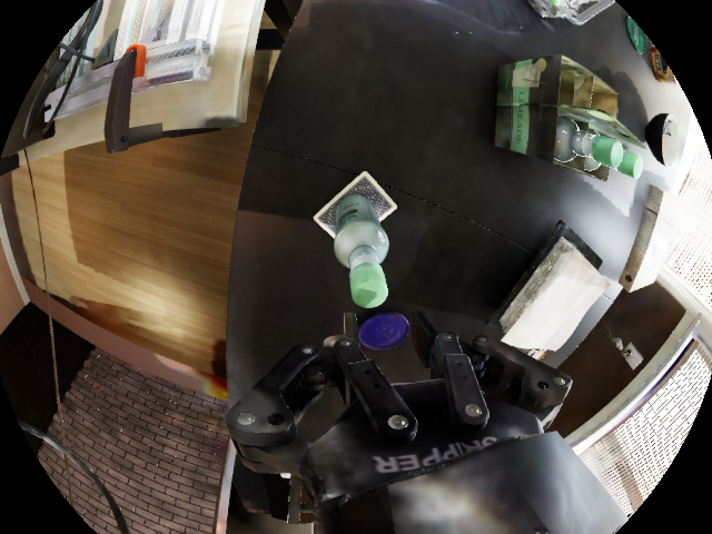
### Report the depth value at the black rectangular slab at (576, 239). Use inches. Round it. Say it as you would aloud.
Twelve inches.

### Which of pixel (550, 70) and the dark blue lid at (395, 328) is at the front, depth-wise?
Pixel (550, 70).

### Estimate the distance from the camera to the long brown box at (645, 247). Use inches. Round it. Say it as you would aloud.
Thirteen inches.

### What's farther from the viewpoint: pixel (525, 65) or pixel (576, 218)?
Pixel (576, 218).

### how far away is the bottle at (356, 218) from the camera in this shot
Use inches. Round it. Say it as you would aloud.
Nine inches.

